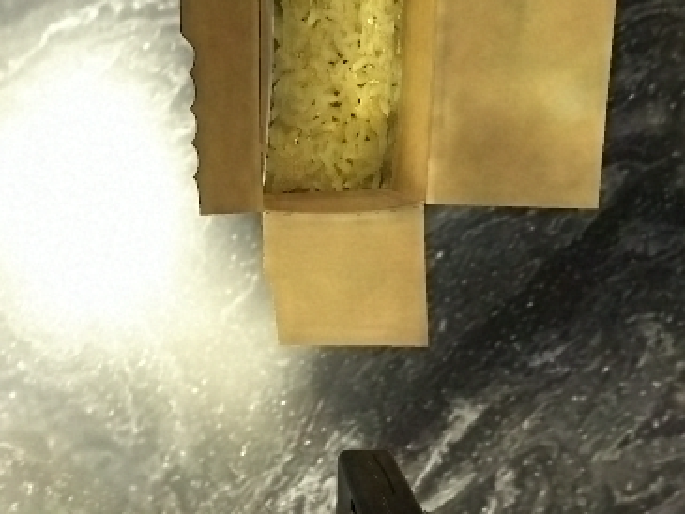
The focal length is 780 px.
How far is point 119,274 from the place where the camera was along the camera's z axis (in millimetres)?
321

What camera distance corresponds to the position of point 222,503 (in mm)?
344

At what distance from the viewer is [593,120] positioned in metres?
0.185

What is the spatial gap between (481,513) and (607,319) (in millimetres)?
105

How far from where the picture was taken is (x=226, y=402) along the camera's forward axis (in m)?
0.337

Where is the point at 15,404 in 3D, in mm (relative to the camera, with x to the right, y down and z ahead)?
(-143, 64, 323)

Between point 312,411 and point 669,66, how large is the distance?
20.8 centimetres

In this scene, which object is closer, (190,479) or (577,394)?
(190,479)

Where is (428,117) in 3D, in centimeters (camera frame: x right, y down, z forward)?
(2.2, -3.6, 21.2)

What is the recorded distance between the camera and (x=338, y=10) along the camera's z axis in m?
0.243

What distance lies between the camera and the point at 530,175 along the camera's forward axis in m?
0.194

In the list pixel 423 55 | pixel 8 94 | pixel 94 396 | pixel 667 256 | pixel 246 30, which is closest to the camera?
pixel 246 30

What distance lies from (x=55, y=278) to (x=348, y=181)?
14.3 centimetres

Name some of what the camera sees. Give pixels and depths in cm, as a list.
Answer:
- yellow speckled block (284, 182): 24.7 cm

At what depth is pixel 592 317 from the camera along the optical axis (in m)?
0.357

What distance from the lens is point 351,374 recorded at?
1.128 feet

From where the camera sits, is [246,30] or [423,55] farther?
[423,55]

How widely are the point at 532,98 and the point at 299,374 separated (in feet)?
0.605
